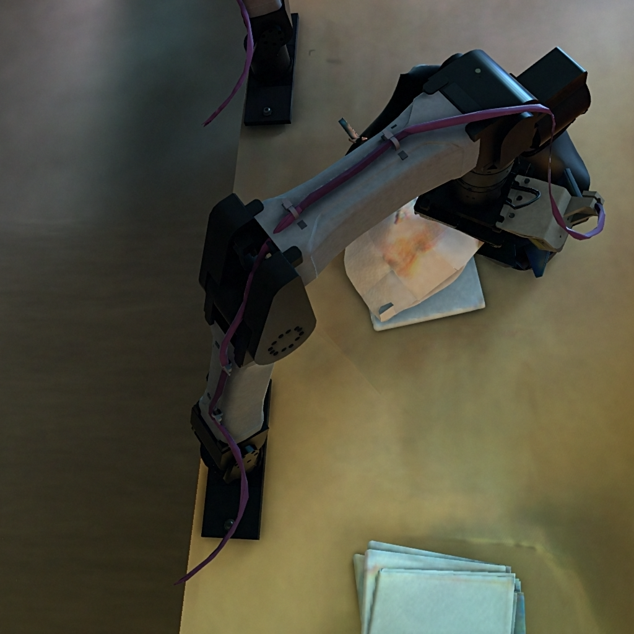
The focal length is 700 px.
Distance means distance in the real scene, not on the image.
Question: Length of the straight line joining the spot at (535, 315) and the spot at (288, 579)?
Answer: about 46.6 cm

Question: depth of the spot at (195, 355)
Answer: about 178.8 cm

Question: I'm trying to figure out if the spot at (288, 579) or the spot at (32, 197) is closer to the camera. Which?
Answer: the spot at (288, 579)

